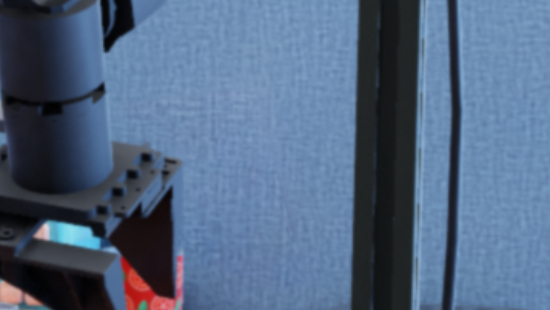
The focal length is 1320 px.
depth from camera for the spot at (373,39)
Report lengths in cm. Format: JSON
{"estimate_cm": 41.6}
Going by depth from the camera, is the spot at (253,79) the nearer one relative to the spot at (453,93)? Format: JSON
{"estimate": false}
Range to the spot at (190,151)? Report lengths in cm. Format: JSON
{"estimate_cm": 109.2}
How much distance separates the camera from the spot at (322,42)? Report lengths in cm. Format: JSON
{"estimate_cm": 107.0}
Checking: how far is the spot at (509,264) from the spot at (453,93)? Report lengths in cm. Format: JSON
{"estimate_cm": 66.4}
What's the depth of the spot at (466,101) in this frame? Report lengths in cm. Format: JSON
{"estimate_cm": 105.1}
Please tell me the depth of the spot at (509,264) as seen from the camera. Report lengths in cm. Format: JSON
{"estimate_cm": 104.9}
